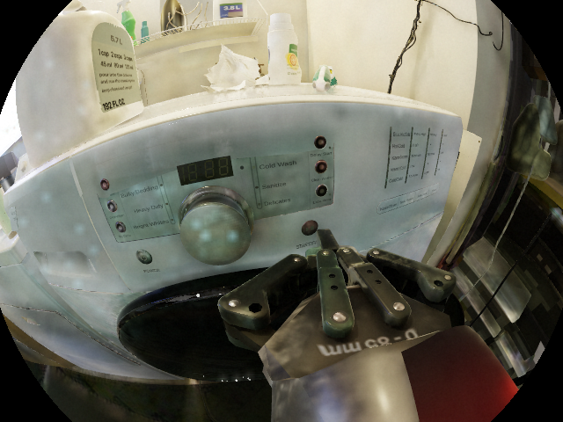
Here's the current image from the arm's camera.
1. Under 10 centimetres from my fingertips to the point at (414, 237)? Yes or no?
no
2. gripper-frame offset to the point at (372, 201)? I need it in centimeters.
right: 5.6 / up: 2.5 / forward: 3.0
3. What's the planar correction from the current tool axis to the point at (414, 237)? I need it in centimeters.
right: 16.2 / down: 4.2
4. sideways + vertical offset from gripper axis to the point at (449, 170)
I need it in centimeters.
right: 21.2 / up: 6.2
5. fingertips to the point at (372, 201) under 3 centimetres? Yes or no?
no
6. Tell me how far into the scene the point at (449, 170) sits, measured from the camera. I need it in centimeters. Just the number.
22.4
